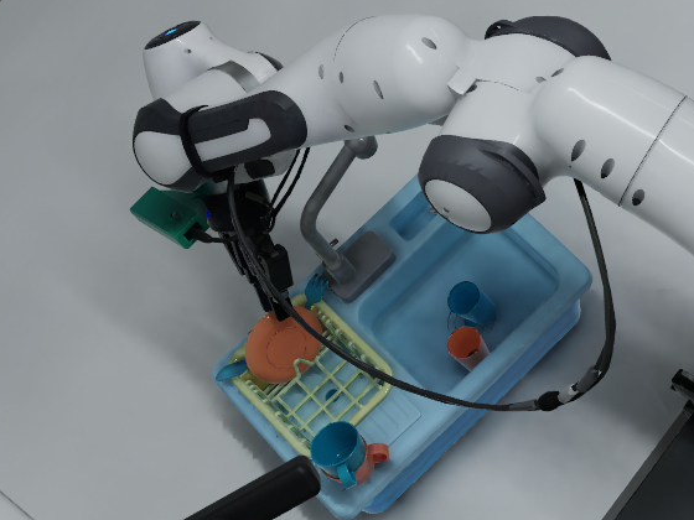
### Find out if the orange small cup seen at (465, 339) is farther than 4 ft from the camera
Yes

### I need to know which of the yellow dish rack seen at (244, 383) and the spot at pixel (250, 136) is farther from the camera.
yellow dish rack seen at (244, 383)

### Could you check which is nearer to the camera, the spot at pixel (55, 452) or the spot at pixel (164, 82)?
spot at pixel (164, 82)

### Need depth of the blue small cup seen at (475, 310) from the camera. Use feet. Leave out the unit.
7.4

### what's the real distance the grey toy faucet seen at (351, 280) to the blue small cup seen at (475, 310)
Use feet. Leave out the unit.
0.5

### What's the depth of the grey toy faucet seen at (351, 280) in this frame (feet)? Leave out the unit.
7.6

### From this vantage point, how far off is the spot at pixel (185, 308) (feet)? Leave out the unit.
8.3

